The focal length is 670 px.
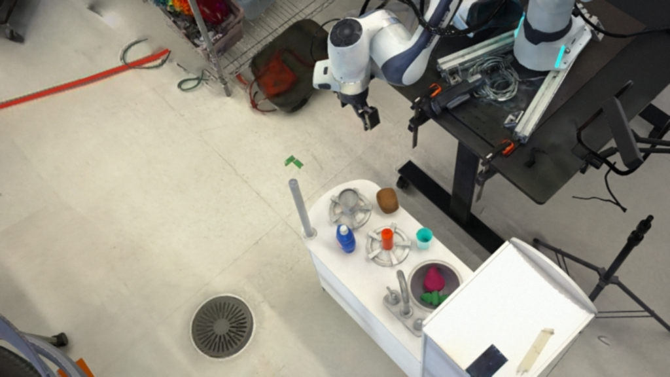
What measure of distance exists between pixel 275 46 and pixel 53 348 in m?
1.467

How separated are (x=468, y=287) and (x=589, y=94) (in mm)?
693

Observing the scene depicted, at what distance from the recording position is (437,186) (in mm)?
2519

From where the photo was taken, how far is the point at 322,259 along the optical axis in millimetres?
2043

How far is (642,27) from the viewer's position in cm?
194.1

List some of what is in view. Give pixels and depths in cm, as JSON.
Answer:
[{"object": "coiled gray cable", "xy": [494, 93], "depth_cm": 186.3}, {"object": "backpack", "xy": [287, 84], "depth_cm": 274.9}, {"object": "tap spout", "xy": [405, 304], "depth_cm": 183.5}, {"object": "brown rounded block", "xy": [383, 195], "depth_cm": 204.7}, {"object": "blue bottle", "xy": [341, 239], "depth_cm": 196.9}]

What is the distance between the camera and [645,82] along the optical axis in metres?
1.858

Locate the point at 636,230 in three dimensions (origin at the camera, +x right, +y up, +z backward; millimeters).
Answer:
(754, -105, -1675)

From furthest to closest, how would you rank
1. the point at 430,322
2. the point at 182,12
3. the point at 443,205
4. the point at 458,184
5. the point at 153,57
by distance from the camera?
1. the point at 153,57
2. the point at 182,12
3. the point at 443,205
4. the point at 458,184
5. the point at 430,322

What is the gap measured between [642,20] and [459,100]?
2.003 ft

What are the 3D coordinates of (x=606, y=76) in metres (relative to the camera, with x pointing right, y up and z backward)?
(0.760, 0.313, -1.880)

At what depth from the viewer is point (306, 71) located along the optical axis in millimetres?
2785

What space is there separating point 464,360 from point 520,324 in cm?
15.2

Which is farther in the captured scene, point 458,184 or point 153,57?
point 153,57

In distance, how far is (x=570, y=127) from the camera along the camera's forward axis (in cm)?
181.7

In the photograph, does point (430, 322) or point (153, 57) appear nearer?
point (430, 322)

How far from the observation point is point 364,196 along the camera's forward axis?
6.939 feet

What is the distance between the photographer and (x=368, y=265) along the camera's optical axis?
2020mm
